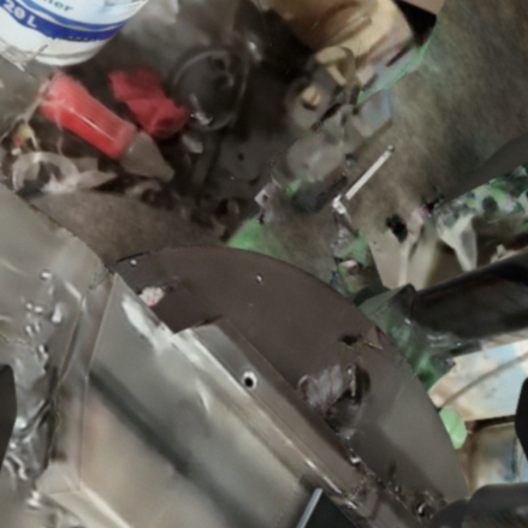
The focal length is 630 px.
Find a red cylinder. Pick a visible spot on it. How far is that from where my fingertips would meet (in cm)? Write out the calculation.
Where the fingertips would meet: at (264, 399), depth ≈ 10.9 cm
Red cylinder: at (77, 102), depth ≈ 99.6 cm
Forward = object depth - fingertip depth = 99.6 - 10.9 = 88.7 cm
Right of the fingertips ≈ -19.8 cm
Down from the fingertips ≈ -33.8 cm
Distance = √(forward² + right² + down²) = √(88.7² + (-19.8)² + (-33.8)²) = 97.0 cm
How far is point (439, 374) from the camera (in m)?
0.51
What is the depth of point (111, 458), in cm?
23.9
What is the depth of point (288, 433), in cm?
27.1
